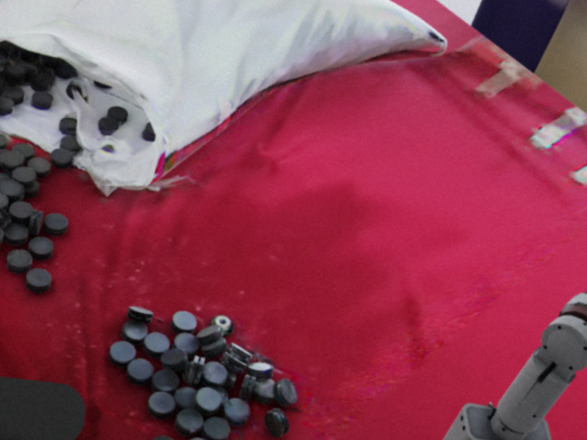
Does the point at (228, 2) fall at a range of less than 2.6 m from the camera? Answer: Yes
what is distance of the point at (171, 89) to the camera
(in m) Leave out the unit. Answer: 1.59
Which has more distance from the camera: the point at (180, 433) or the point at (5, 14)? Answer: point at (5, 14)
